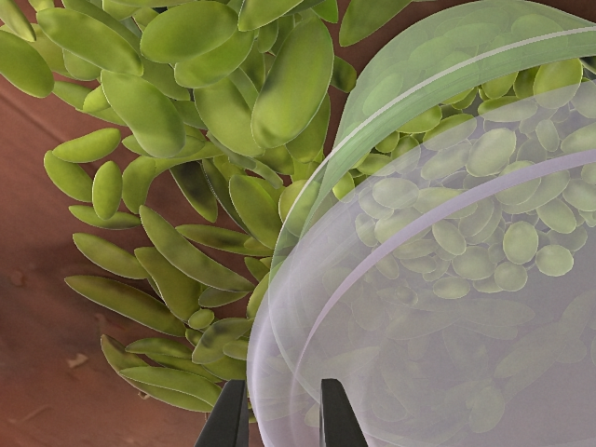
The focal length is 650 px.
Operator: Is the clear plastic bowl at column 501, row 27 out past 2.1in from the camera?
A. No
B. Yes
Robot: B
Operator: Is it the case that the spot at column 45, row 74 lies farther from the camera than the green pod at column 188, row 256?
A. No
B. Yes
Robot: A
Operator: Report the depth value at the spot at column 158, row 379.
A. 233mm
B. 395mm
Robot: A
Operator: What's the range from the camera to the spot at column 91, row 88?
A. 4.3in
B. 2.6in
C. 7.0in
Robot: C
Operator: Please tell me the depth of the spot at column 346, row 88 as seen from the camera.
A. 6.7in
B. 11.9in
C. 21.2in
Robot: A
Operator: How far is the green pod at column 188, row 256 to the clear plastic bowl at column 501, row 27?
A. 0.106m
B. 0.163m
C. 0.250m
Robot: A
